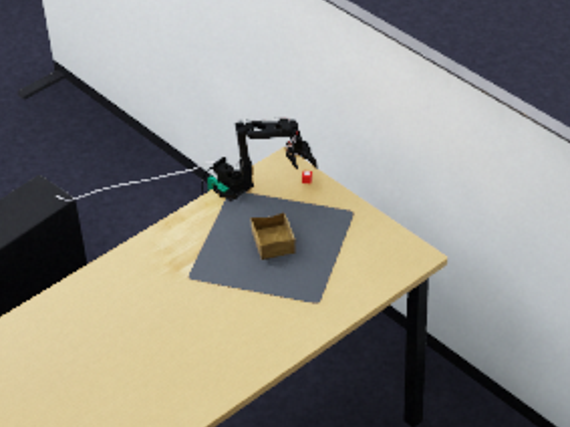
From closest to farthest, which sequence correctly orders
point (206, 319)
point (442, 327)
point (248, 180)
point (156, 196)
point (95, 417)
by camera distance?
point (95, 417), point (206, 319), point (248, 180), point (442, 327), point (156, 196)

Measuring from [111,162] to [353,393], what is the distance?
1.508 metres

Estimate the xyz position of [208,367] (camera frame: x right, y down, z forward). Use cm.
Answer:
(-20.6, 41.4, 388.8)

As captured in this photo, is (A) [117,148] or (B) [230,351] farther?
(A) [117,148]

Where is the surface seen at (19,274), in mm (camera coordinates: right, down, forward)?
(-901, 208, 4886)

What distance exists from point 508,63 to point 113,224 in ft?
5.967

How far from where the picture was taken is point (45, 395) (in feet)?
12.584

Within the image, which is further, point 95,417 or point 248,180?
point 248,180

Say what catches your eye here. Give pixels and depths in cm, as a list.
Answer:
- dark grey mat [236, 266]: 416.1 cm
- brown box [270, 246]: 415.7 cm

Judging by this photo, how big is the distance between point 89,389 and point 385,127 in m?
1.270

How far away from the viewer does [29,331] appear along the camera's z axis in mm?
4009

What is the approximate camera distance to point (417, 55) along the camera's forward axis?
4.162 meters

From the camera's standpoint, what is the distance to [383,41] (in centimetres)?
425.3

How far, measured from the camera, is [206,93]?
522.1 centimetres

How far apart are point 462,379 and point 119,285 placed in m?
1.296

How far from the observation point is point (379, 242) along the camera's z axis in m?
4.216

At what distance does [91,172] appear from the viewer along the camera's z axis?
5631 mm

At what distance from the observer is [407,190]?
4542 millimetres
